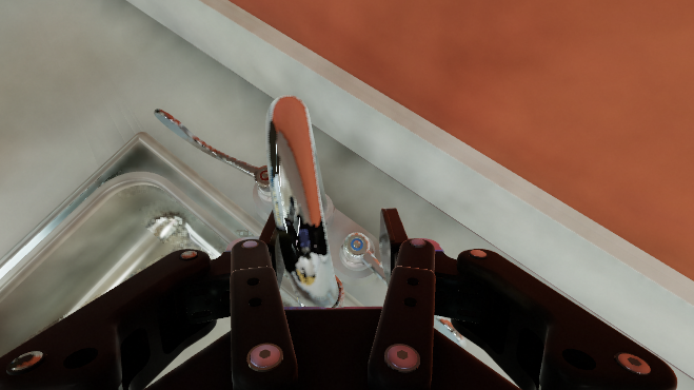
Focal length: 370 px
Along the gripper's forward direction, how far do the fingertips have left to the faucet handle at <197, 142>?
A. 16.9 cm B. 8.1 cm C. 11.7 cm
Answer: A
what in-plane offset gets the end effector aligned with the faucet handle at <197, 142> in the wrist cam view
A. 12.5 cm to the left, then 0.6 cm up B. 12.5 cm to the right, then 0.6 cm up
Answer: A
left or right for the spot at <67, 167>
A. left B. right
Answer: A
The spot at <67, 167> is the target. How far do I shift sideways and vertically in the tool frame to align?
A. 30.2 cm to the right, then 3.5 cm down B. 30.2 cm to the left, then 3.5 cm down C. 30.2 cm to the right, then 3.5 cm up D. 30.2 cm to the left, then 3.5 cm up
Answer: B
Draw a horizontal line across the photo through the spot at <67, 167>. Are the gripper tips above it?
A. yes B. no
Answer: B
